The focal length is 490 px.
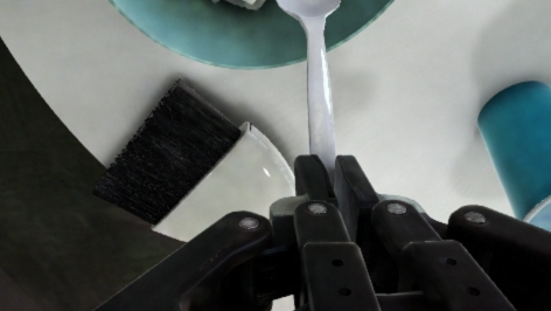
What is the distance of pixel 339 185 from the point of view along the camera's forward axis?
0.16 metres

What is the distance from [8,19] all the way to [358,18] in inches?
8.95

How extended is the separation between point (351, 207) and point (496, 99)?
0.980 ft

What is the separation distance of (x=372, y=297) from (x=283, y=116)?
0.31 meters

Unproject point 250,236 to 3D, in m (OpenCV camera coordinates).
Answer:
(-0.006, 0.019, 0.115)

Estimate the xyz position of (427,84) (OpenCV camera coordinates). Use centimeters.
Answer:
(11.8, -5.4, 38.8)

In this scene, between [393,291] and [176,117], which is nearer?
[393,291]

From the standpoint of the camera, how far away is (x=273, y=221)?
0.13 m

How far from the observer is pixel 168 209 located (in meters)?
0.42

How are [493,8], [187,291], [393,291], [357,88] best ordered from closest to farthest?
1. [187,291]
2. [393,291]
3. [493,8]
4. [357,88]

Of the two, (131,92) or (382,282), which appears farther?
(131,92)

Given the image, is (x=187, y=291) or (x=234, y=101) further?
(x=234, y=101)

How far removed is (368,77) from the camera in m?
0.38

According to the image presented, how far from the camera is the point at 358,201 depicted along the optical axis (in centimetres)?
13.7

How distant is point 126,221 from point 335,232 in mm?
1590

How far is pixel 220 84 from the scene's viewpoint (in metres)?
0.37

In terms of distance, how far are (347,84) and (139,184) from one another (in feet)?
0.62

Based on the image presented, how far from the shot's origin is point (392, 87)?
0.39 m

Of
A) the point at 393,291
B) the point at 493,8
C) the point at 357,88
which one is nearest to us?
the point at 393,291

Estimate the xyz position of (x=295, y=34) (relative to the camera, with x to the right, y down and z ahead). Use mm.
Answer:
(12, -71, 293)

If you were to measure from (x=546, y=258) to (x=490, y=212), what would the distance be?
0.76 inches

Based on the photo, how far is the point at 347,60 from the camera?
1.199 feet

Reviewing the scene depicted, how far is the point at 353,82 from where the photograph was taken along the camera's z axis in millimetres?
380
